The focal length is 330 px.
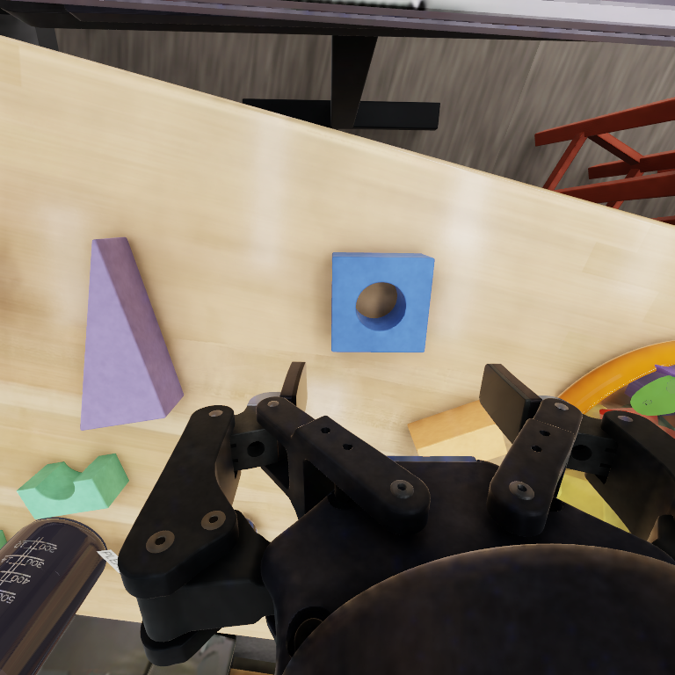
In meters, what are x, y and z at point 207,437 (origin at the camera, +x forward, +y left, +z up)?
(0.096, 0.038, -0.029)

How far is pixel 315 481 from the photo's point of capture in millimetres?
97

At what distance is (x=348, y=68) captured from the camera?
601 mm

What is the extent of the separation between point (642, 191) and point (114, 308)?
947 mm

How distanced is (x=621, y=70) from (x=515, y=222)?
4.465ft

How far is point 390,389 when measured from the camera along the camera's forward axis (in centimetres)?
31.4

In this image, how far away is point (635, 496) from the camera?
9.5cm

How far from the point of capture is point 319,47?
3.415ft

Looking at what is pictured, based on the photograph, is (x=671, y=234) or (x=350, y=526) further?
(x=671, y=234)

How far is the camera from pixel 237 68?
1.058m

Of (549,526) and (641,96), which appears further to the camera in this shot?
(641,96)

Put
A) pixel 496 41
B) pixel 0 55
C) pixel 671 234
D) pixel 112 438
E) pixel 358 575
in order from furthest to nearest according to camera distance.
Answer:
1. pixel 496 41
2. pixel 112 438
3. pixel 671 234
4. pixel 0 55
5. pixel 358 575

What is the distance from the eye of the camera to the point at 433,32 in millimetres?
268

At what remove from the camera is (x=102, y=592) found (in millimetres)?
402

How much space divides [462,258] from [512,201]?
5.6 centimetres

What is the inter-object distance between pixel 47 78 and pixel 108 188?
74 millimetres

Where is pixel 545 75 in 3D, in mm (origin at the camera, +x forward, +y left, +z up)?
(1068, -678, 856)
